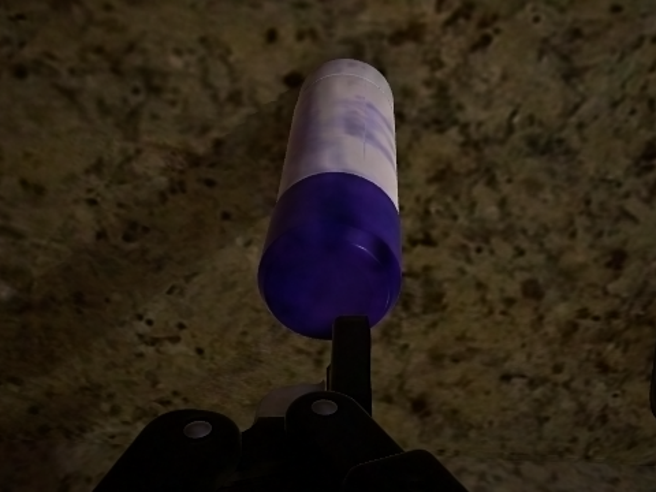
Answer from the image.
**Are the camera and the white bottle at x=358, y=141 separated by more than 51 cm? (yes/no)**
no

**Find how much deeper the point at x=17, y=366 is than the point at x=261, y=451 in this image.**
I'd say 25.6 cm.

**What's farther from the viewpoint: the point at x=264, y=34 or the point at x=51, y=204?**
The point at x=51, y=204 is further away.

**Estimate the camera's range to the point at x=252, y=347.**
The camera is 36.2 cm from the point at x=252, y=347.

